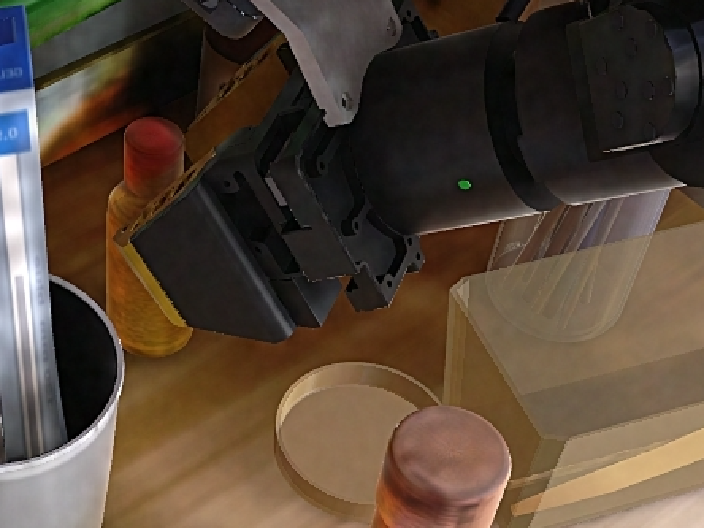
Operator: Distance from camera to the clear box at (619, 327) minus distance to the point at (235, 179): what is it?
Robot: 12.4 cm
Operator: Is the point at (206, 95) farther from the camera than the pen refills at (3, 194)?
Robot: yep
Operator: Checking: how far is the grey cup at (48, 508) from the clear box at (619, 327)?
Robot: 23.2 cm
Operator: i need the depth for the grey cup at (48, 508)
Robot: 47.1 cm
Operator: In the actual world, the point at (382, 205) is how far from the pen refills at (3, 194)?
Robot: 11.2 cm
